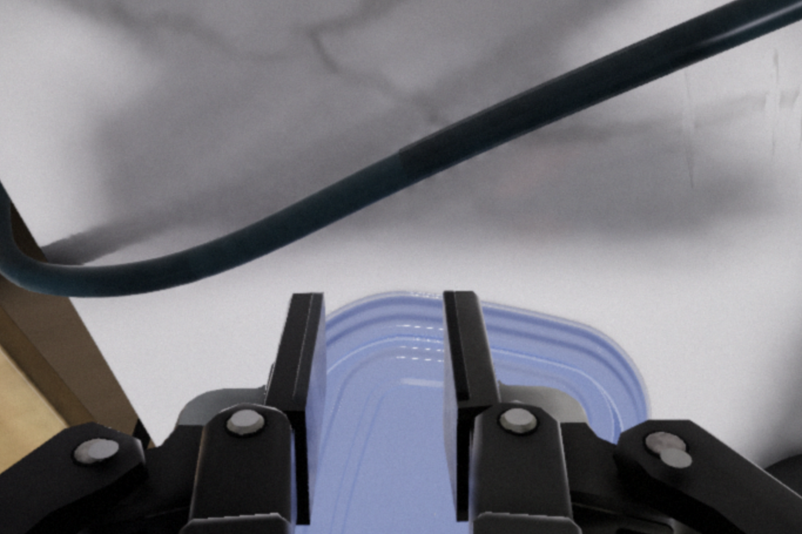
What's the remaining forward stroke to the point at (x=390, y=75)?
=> 80 millimeters
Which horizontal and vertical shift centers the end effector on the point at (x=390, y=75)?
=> 1 millimeter right and 30 millimeters up
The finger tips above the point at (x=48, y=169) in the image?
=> no
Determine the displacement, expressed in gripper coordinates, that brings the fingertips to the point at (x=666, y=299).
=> 80 millimeters right, then 35 millimeters down, then 81 millimeters forward
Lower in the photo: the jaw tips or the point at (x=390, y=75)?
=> the jaw tips
